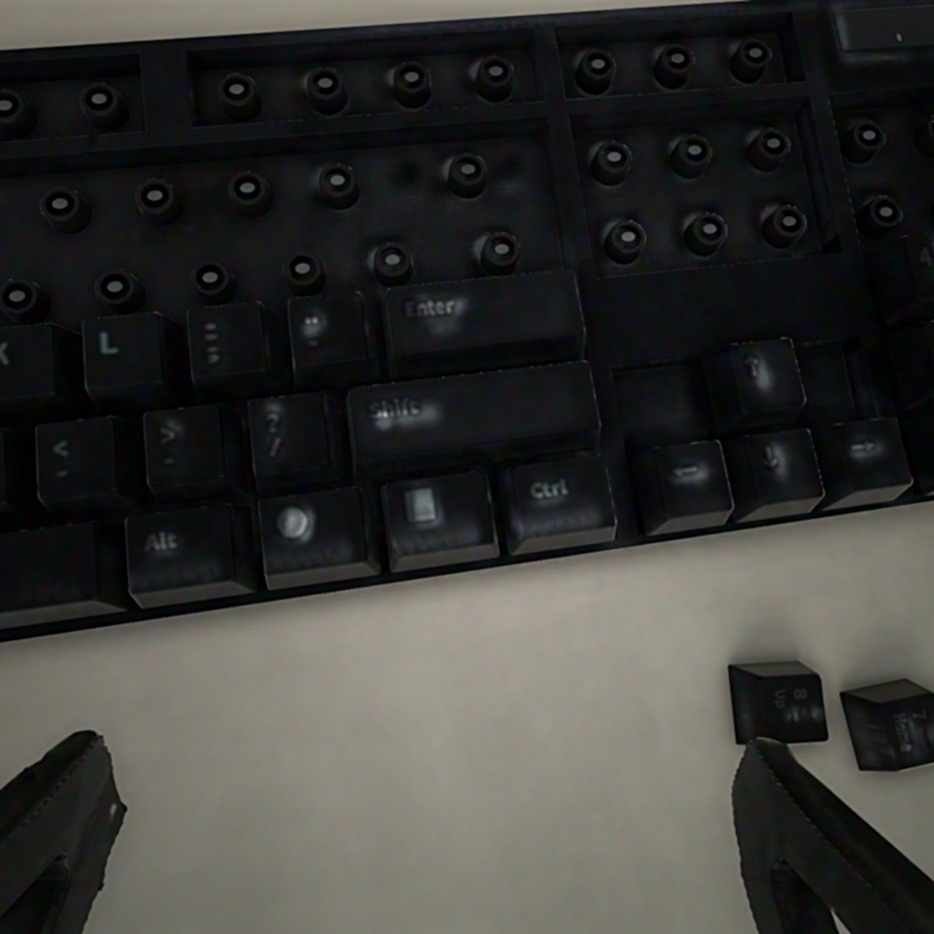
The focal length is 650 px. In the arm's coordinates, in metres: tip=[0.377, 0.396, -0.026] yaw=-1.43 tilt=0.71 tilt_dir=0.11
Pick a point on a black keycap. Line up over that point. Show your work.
Black keycap: at (878, 711)
Spot straight below the gripper: (427, 703)
Gap right in the image ≈ 0.097 m
Gap up in the image ≈ 0.000 m
Image right, in the arm's axes = (cos(yaw), sin(yaw)) = (cos(-1.43), sin(-1.43)) = (0.140, -0.990)
Image up, in the arm's axes = (-sin(yaw), cos(yaw)) = (0.990, 0.140)
Move = gap right × image right + gap up × image up = 0.097 × (0.140, -0.990) + 0.000 × (0.990, 0.140) = (0.014, -0.096) m
Target = tip + move = (0.377, 0.396) + (0.014, -0.096) = (0.391, 0.300) m
Length of the move = √(0.014² + (-0.096)²) = 0.097 m
Lined up before the move (within 0.02 m)? 0.097 ≥ 0.02, so no
